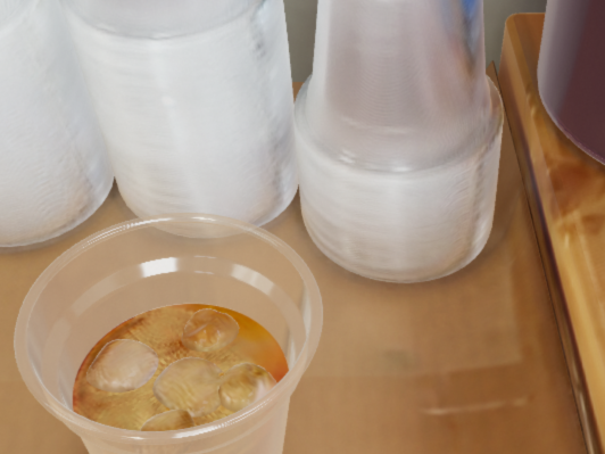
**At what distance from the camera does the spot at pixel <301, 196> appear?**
approximately 45.4cm

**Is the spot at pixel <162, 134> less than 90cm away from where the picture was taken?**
yes

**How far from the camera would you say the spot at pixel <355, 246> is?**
approximately 43.4cm

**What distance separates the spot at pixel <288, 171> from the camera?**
approximately 45.9cm

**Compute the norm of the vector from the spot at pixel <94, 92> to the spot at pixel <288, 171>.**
approximately 9.8cm

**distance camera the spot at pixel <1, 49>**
approximately 37.6cm

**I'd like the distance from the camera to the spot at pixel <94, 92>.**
approximately 41.2cm

